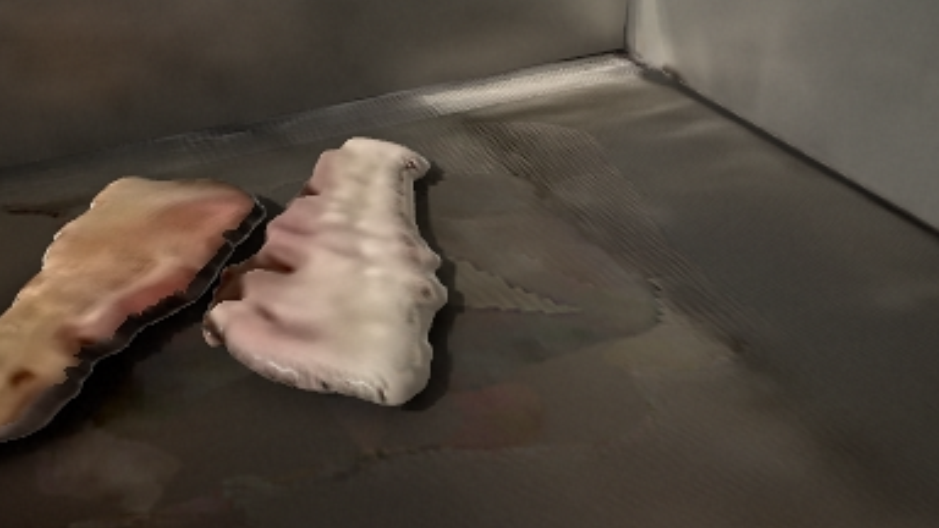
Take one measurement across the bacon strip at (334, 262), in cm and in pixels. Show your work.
Actual span ≈ 5.6 cm
Edge pixels: (263, 246), (447, 288)
Span in the image = sqrt((447 - 263)^2 + (288 - 246)^2) = 189 px
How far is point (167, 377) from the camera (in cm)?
21.7
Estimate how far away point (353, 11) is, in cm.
33.7
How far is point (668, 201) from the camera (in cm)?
28.9
